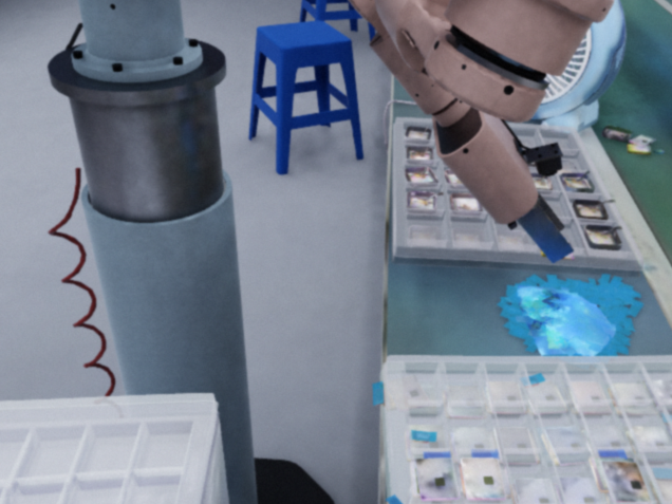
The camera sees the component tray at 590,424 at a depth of 568mm.
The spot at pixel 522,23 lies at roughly 318mm from the camera.
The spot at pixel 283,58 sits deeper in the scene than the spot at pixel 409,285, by 1612mm.
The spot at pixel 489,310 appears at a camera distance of 744mm.
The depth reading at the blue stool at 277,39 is 2446mm.
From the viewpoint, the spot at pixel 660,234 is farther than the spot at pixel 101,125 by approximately 155mm.
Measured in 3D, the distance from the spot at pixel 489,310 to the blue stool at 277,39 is 1924mm.
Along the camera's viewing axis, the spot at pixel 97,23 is 697mm out.
